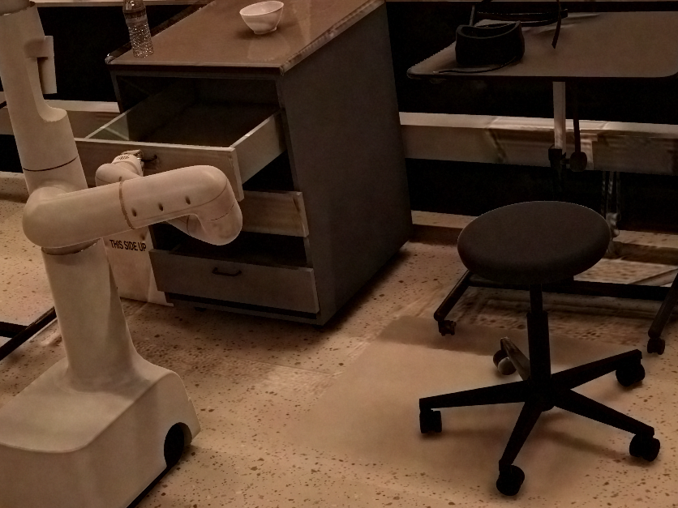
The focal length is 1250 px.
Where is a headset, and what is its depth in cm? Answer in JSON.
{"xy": [467, 49], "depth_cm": 328.9}
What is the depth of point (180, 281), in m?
3.972
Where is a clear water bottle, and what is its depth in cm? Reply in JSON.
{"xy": [136, 7], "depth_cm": 356.7}
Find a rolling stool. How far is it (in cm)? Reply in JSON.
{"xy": [542, 249], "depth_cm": 287.3}
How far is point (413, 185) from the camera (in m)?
4.269
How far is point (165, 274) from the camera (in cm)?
399.1
